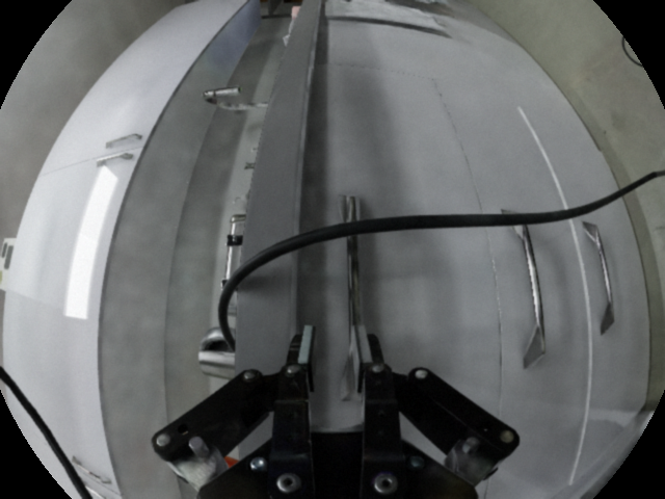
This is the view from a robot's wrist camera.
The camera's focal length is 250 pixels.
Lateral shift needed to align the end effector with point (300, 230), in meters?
Left by 0.031 meters.
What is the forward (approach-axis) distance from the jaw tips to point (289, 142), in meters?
About 0.098 meters.
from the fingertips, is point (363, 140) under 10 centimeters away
No.
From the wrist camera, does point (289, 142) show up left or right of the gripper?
Left.
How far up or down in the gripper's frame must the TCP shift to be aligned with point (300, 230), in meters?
Up by 0.048 meters.
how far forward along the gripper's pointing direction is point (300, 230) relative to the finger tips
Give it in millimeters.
About 104 millimeters.
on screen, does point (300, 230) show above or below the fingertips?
Above.
